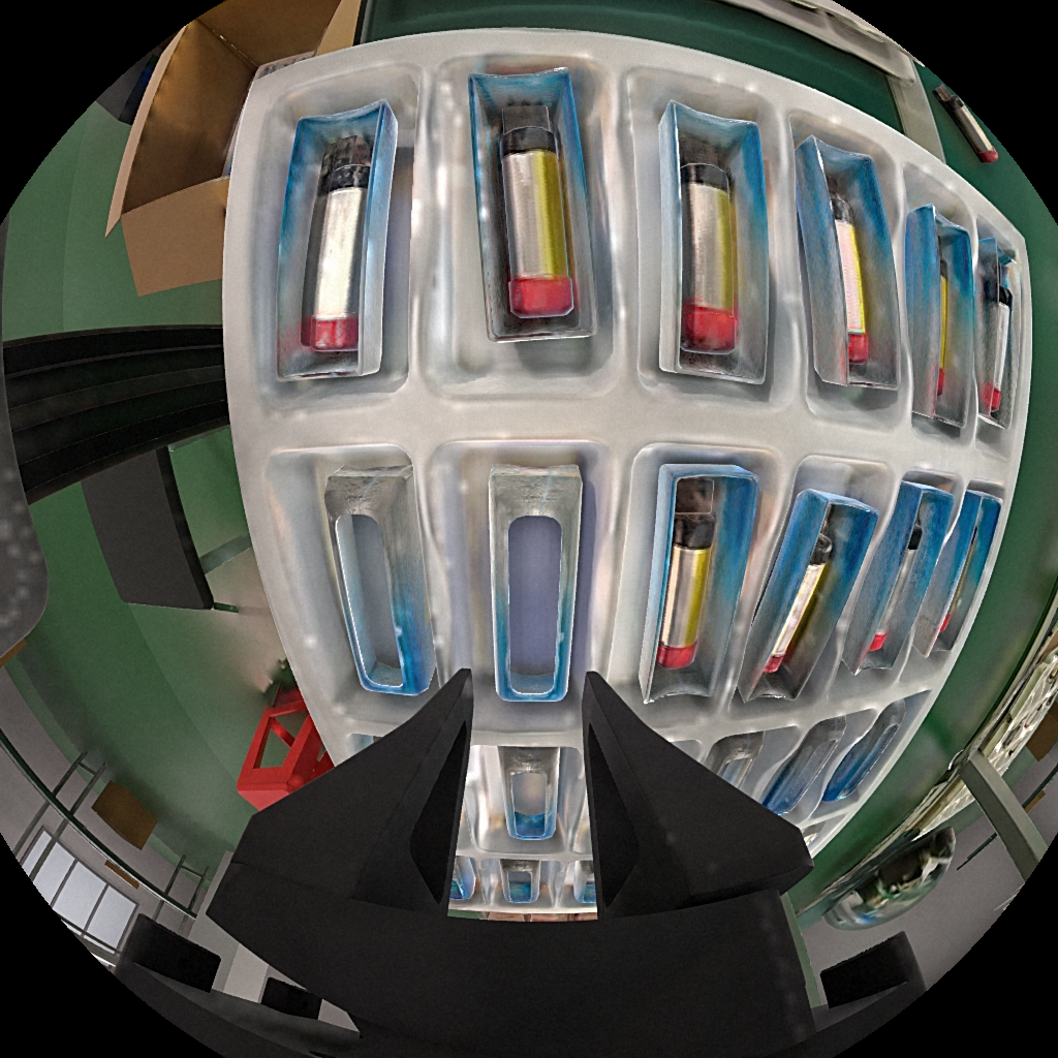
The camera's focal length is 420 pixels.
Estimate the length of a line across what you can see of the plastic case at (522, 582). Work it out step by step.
True span ≈ 2.4 cm
Edges: (491, 582), (576, 582)
Span in the image = 576 − 491 = 85 px
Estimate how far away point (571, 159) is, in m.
0.08
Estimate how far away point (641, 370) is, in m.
0.11
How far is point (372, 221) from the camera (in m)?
0.08
